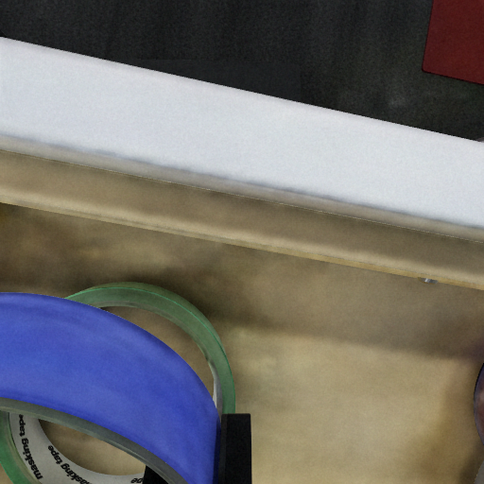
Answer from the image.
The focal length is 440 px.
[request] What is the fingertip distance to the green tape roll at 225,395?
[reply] 66 mm.
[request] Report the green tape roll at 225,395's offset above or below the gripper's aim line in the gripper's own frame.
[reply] 42 mm down.
